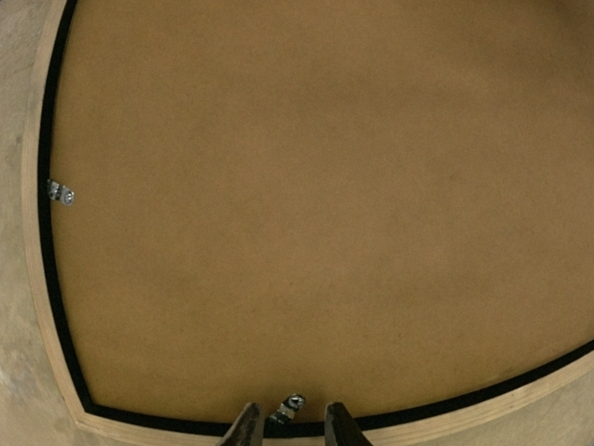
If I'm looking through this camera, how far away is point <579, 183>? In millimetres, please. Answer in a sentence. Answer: Looking through the camera, point <579, 183> is about 99 millimetres away.
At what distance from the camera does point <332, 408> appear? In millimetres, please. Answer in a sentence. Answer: The range from the camera to point <332, 408> is 88 millimetres.
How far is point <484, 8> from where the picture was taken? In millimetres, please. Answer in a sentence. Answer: Looking through the camera, point <484, 8> is about 98 millimetres away.
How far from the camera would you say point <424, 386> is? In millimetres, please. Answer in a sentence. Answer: Along the camera's viewing axis, point <424, 386> is 104 millimetres out.
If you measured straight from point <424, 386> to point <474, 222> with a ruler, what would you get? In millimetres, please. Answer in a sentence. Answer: The actual distance between point <424, 386> and point <474, 222> is close to 72 millimetres.
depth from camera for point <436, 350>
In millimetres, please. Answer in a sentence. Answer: The range from the camera to point <436, 350> is 104 millimetres.
